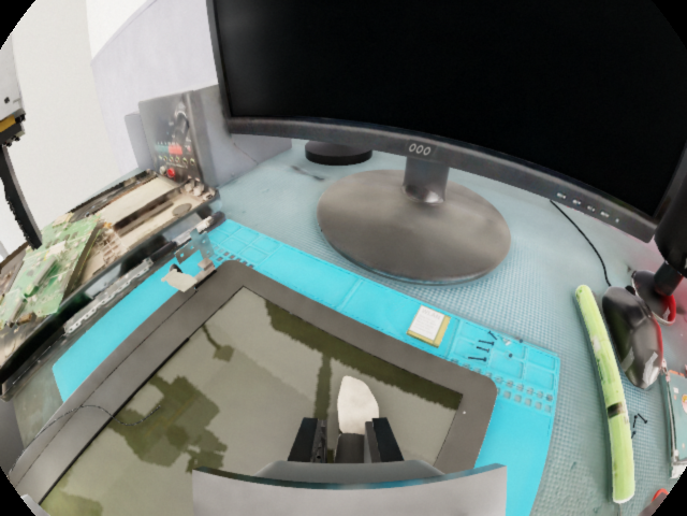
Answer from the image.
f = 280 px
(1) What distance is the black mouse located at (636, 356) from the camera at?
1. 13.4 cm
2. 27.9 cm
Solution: 1
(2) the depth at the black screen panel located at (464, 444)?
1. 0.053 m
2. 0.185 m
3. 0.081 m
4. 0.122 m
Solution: 4
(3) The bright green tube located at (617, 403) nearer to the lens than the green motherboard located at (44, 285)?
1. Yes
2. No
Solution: 1
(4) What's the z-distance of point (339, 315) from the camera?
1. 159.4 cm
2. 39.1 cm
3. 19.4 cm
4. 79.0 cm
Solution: 3
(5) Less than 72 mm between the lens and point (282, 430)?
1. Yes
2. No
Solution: 2
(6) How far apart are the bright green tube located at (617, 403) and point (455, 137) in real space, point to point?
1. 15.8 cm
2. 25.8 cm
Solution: 2
